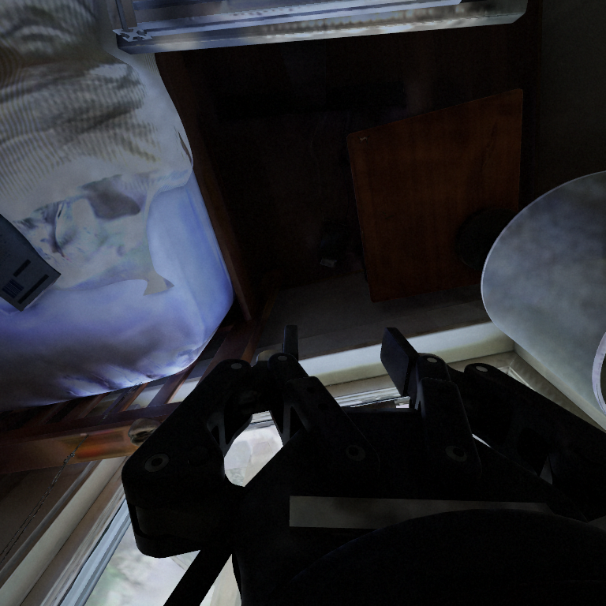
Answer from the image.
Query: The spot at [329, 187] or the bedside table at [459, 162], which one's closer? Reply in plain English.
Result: The bedside table at [459, 162] is closest.
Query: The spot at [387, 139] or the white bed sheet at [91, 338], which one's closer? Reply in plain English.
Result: The white bed sheet at [91, 338] is closest.
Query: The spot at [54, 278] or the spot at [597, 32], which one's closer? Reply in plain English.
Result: The spot at [54, 278] is closest.
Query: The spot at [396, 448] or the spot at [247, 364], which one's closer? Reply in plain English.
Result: The spot at [396, 448] is closest.
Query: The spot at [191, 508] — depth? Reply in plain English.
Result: I'd say 7.0cm.
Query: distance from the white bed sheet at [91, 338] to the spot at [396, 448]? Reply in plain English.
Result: They're about 64.2cm apart.
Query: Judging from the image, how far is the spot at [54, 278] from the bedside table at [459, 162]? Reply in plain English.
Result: That's roughly 82.9cm.
